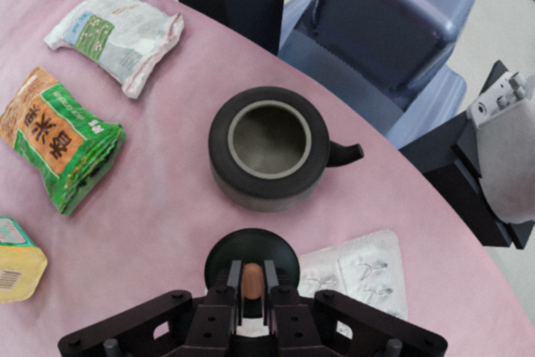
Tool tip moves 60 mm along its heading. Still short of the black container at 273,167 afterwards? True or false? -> true
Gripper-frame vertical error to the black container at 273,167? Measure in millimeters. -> To line the gripper up with the black container at 273,167 in its own frame, it must move 61 mm up.
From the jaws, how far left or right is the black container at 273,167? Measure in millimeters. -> The lateral shift required before the jaws line up with the black container at 273,167 is 18 mm to the right.
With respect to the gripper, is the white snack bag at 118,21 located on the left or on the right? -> Measured against the claw, the white snack bag at 118,21 lies left.
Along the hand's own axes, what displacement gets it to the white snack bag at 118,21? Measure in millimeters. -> The hand-frame displacement from the fingertips to the white snack bag at 118,21 is 145 mm to the left, 227 mm up and 110 mm forward.
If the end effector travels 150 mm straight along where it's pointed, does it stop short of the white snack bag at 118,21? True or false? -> false
